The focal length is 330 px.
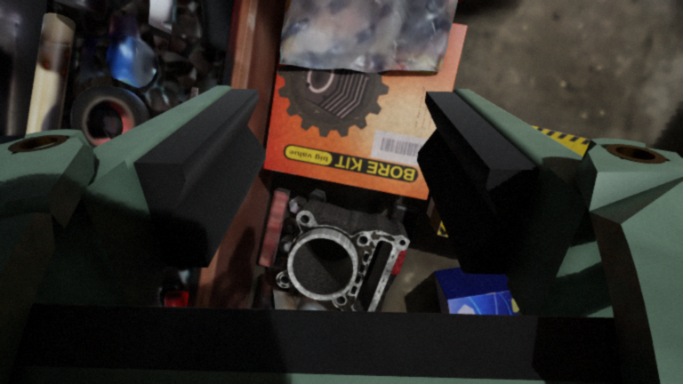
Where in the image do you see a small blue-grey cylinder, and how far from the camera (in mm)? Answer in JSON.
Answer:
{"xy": [132, 65], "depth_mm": 282}

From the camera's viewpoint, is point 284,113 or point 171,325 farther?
point 284,113

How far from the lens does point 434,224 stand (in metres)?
0.351

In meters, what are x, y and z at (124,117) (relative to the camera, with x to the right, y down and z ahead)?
(-0.191, -0.065, 0.294)

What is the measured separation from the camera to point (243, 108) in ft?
0.265

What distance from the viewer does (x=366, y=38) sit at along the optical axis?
28.3 centimetres

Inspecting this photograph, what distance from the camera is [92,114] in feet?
0.985

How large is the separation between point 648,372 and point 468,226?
0.153 ft

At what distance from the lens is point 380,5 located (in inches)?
10.65

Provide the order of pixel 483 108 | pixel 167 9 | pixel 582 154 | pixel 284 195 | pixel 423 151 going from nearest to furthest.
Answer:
pixel 483 108, pixel 423 151, pixel 167 9, pixel 582 154, pixel 284 195

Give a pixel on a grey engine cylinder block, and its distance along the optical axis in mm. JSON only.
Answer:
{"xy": [333, 280], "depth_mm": 373}

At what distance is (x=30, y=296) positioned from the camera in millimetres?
25

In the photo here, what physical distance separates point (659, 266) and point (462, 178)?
0.051m

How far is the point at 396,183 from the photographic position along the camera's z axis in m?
0.321

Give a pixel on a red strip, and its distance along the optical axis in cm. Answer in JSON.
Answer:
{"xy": [274, 237], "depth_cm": 41.4}

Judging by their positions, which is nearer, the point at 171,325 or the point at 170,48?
the point at 171,325

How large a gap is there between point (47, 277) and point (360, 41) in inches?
11.06

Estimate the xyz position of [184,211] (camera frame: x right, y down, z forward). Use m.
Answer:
(-0.029, 0.003, 0.061)

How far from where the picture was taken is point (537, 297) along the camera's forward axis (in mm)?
50
